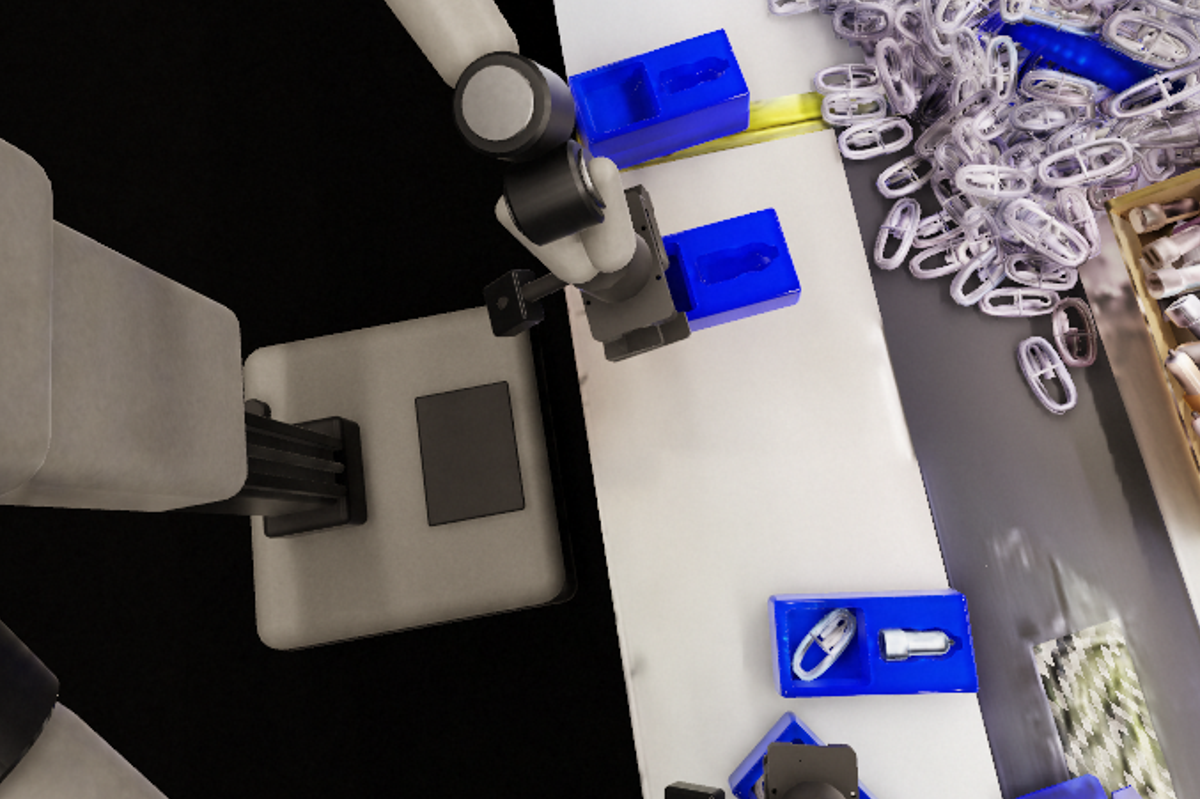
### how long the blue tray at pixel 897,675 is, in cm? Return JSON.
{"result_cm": 16.6}

